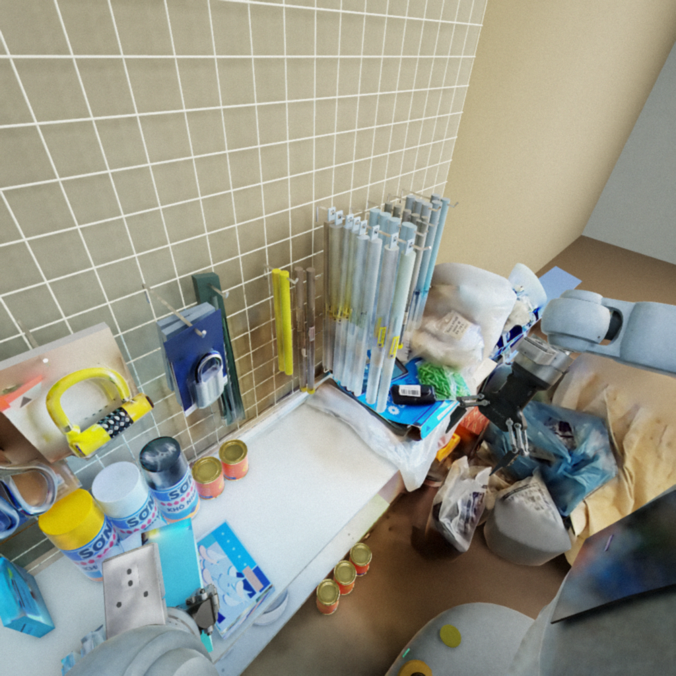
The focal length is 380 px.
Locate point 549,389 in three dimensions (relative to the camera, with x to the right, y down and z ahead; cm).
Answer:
(69.0, 16.9, 123.7)

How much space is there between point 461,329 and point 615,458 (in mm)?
534

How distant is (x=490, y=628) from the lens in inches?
28.12

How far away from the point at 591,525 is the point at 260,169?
1115 millimetres

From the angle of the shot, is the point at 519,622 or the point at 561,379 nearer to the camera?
the point at 519,622

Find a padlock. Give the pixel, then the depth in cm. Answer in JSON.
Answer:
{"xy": [192, 352], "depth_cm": 46.1}

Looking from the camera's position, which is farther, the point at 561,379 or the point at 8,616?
the point at 561,379

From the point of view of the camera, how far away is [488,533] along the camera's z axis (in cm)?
102.3

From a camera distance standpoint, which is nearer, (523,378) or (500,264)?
(523,378)

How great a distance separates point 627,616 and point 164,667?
0.825ft

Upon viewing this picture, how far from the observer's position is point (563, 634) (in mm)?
245

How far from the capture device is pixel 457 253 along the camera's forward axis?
51.66 inches

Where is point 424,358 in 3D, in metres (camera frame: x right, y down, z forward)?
(0.228, 0.055, 1.002)

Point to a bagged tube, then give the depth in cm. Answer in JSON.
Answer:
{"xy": [385, 276], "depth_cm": 62.6}

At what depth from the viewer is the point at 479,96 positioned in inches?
37.26

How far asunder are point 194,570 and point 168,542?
5.2cm

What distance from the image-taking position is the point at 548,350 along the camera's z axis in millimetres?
564

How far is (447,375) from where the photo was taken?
0.95 meters

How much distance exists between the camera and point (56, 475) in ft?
1.62
